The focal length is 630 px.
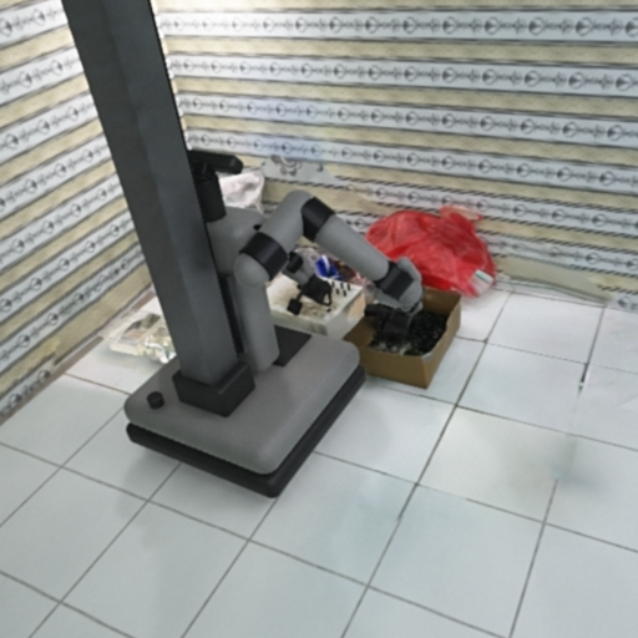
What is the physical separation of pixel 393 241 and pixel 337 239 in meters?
0.859

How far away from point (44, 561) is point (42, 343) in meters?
0.784

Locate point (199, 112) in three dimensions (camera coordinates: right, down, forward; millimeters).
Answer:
(-440, -761, 2438)

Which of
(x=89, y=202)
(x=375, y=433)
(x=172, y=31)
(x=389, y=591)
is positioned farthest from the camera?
(x=172, y=31)

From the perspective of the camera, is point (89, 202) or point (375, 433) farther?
point (89, 202)

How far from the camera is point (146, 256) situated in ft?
4.455

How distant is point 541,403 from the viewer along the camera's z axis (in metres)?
1.727

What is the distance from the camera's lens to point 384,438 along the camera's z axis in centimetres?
169.0

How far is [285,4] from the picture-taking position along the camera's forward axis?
2.041m

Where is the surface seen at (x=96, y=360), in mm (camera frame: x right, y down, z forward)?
(-736, 142, 2130)

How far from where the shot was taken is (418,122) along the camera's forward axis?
2040mm

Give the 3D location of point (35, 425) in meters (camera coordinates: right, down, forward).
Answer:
(-0.840, 0.320, 1.899)

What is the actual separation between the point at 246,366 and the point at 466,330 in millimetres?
812

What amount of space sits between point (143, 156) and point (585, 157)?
1.282 metres

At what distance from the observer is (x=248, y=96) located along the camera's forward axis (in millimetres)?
2294

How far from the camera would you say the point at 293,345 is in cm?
173.0

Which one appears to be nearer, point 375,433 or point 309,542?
point 309,542

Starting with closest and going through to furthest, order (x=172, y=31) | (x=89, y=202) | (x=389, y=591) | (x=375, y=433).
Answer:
1. (x=389, y=591)
2. (x=375, y=433)
3. (x=89, y=202)
4. (x=172, y=31)

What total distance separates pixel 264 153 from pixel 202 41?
416mm

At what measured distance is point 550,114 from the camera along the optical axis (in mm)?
1830

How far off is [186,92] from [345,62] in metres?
0.680

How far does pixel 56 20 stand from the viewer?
6.347ft

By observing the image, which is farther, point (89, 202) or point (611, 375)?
point (89, 202)
